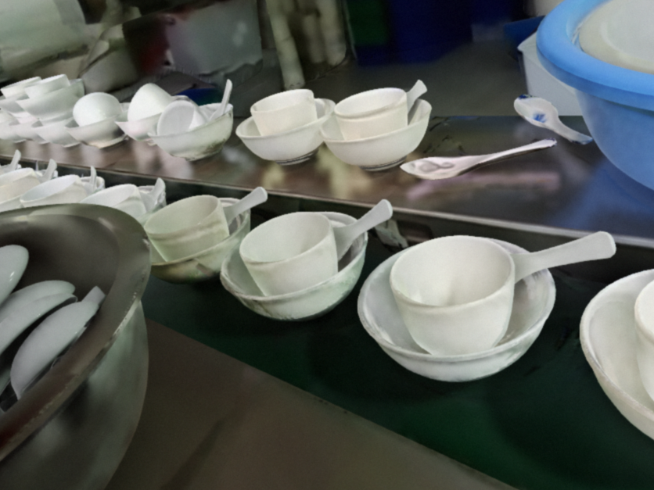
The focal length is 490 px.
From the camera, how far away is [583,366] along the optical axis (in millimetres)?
277

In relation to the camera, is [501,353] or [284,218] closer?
[501,353]

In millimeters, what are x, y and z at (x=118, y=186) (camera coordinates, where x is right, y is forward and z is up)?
(-232, 562, 65)

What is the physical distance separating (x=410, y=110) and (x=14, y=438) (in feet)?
1.47

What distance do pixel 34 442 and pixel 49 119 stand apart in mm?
840

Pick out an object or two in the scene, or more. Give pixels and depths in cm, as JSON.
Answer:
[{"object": "bowl", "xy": [393, 148], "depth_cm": 44.7}, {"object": "cup", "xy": [425, 281], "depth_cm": 31.8}]

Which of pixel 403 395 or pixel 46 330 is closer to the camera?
pixel 46 330

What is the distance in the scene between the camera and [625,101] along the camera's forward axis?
25.4 centimetres

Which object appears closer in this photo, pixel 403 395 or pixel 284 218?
pixel 403 395

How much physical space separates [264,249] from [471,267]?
165 mm

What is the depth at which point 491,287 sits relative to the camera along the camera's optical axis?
11.96 inches

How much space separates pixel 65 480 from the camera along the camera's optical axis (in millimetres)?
186

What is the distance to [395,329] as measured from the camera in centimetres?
31.8

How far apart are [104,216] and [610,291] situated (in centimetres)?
27.9

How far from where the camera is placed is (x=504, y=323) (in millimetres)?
270

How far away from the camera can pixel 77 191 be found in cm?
61.4

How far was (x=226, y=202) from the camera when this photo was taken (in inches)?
19.57

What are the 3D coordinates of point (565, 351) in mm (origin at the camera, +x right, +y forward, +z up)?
(145, 290, -64)
